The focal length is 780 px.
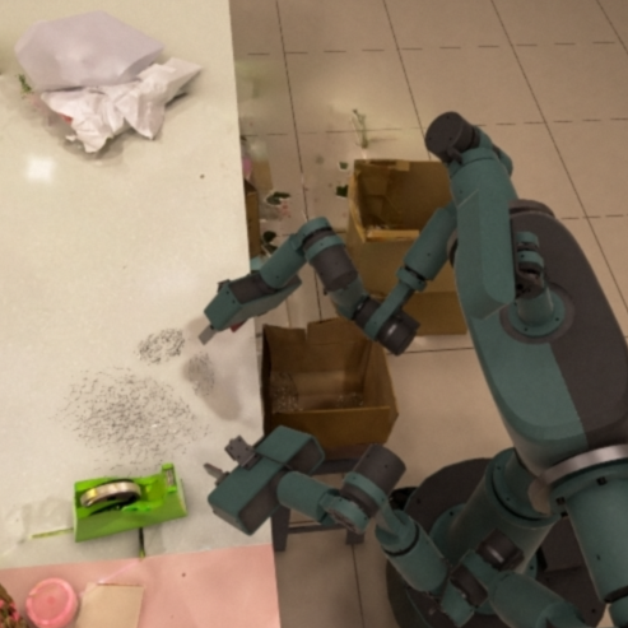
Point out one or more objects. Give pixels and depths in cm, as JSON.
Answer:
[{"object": "green tape dispenser", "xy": [98, 520], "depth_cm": 113.3}, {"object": "tape roll", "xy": [103, 493], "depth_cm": 111.5}, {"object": "pink roll", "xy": [55, 610], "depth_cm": 109.4}, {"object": "cream square", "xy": [120, 614], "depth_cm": 111.6}]

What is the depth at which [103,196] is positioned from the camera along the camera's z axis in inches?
62.25

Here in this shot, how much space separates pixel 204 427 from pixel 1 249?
0.559 m

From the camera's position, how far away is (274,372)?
5.792 feet

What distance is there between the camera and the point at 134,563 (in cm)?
116.2

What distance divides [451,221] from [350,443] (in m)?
0.503

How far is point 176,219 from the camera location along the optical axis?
155.4 centimetres

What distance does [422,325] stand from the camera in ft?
7.935

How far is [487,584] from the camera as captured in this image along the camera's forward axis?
3.518 feet

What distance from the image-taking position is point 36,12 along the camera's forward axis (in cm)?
193.5

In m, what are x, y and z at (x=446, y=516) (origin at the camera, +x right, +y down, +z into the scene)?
(0.311, 0.475, 1.844)

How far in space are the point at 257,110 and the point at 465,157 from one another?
6.512 feet

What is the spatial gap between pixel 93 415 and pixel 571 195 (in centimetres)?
212.8

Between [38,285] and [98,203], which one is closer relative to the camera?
[38,285]

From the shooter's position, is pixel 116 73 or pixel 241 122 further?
pixel 241 122

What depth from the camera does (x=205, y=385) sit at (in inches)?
52.73

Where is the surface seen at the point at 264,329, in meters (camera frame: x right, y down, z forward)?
(-0.099, 0.030, 1.552)

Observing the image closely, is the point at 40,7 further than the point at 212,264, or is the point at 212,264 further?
the point at 40,7
